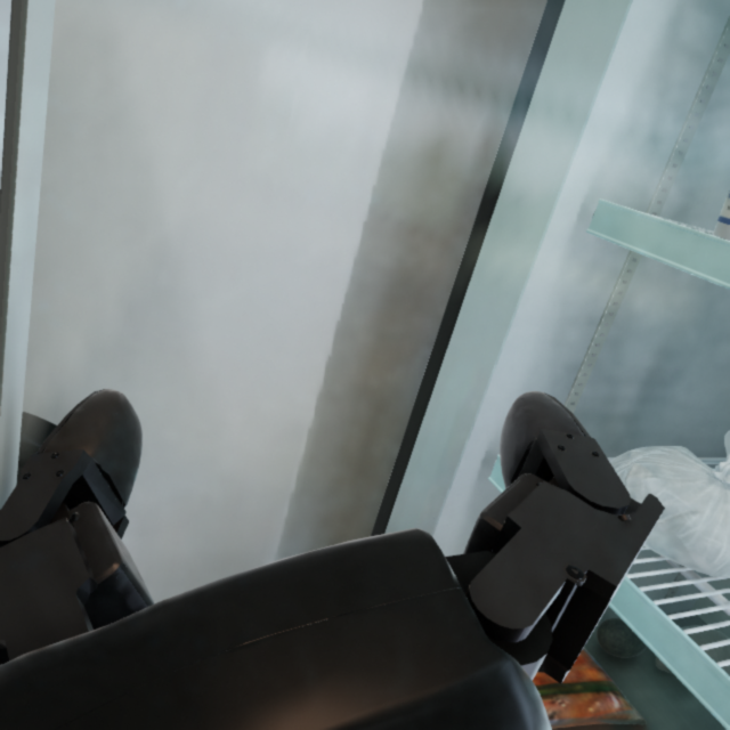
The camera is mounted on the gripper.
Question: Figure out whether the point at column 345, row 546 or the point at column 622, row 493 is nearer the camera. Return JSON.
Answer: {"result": "point at column 345, row 546"}

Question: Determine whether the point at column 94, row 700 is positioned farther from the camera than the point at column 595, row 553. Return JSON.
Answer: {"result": false}

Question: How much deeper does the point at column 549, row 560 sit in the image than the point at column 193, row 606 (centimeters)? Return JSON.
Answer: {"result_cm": 2.1}

